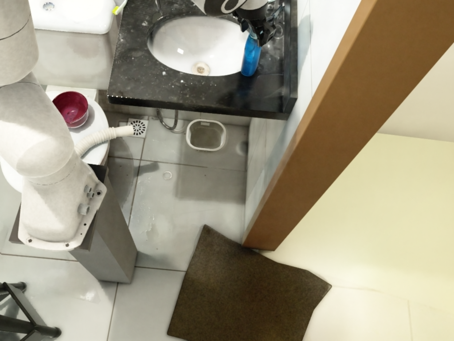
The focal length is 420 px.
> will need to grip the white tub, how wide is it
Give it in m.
I'd put it at 0.19 meters.
